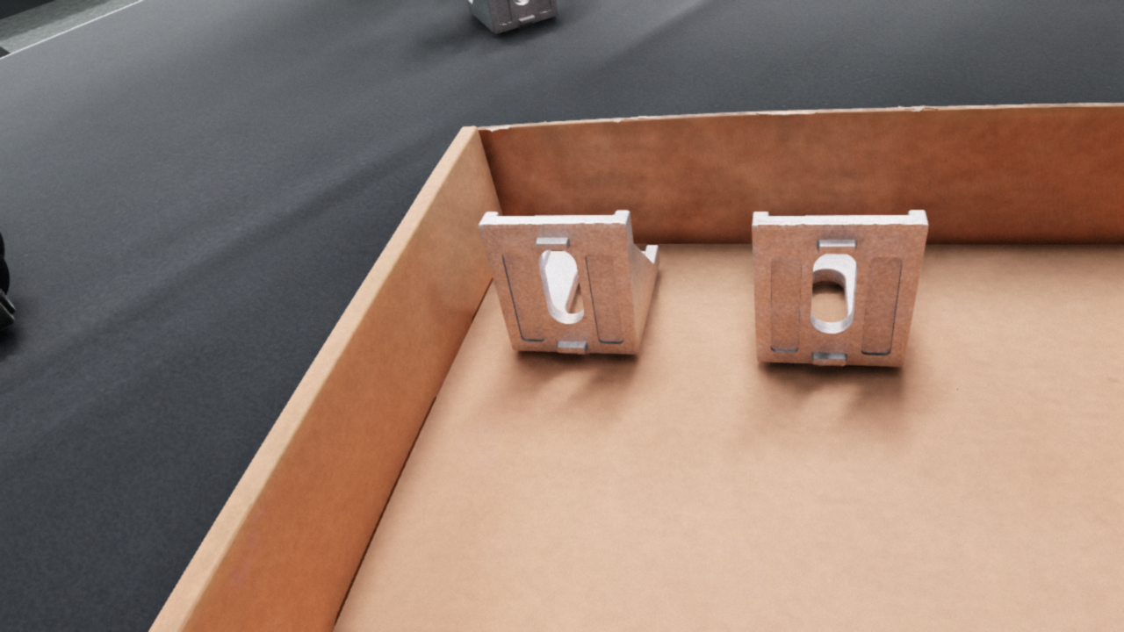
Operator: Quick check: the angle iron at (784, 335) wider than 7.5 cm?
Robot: nope
